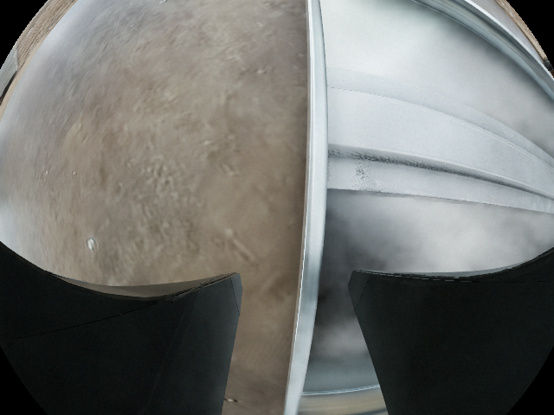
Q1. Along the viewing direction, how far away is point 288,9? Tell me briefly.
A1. Looking through the camera, point 288,9 is about 12.4 centimetres away.

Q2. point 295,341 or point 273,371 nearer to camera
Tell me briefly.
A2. Out of point 295,341 and point 273,371, closest to the camera is point 295,341.

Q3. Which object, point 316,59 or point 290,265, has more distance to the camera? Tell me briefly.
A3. Measured from the camera, the farther of point 316,59 and point 290,265 is point 290,265.

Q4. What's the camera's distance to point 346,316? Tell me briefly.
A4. The camera sees point 346,316 at a depth of 11.7 centimetres.

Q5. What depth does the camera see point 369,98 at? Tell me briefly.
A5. Point 369,98 has a depth from the camera of 10.9 centimetres.

